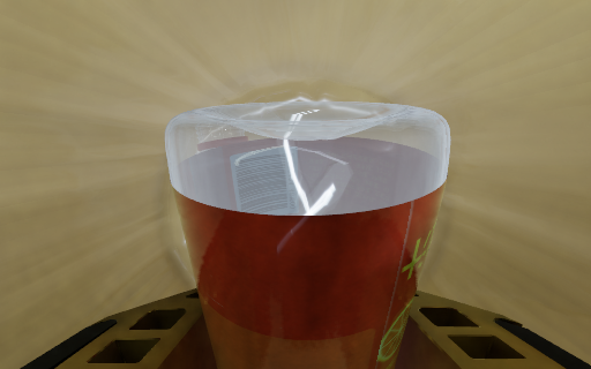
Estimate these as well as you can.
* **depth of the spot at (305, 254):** 3.2 cm.
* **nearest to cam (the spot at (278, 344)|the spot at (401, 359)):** The spot at (278, 344).
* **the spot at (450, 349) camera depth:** 4.8 cm.
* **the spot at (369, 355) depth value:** 4.5 cm.
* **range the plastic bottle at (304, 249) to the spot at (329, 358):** 2.5 cm.
